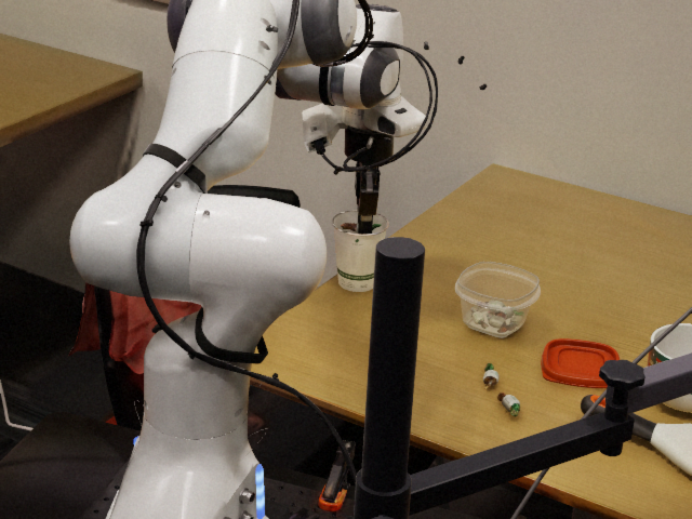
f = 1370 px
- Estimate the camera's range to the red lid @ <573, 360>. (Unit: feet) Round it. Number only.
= 7
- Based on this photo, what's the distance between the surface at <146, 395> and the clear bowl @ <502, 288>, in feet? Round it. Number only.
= 3
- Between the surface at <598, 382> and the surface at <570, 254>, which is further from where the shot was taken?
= surface at <570, 254>
